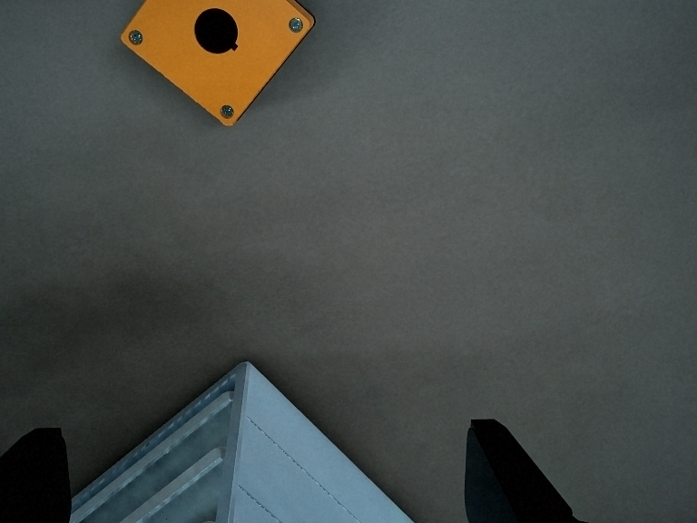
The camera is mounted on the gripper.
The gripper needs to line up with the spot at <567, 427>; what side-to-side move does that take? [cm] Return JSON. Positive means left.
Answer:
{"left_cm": -21.4}
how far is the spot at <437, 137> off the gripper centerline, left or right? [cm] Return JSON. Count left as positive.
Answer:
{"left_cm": -9.5}
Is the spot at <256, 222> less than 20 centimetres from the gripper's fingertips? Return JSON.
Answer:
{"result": false}
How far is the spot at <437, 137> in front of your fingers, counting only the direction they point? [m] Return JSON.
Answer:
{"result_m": 0.305}
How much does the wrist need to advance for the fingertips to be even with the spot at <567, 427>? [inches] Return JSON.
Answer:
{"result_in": 13.5}
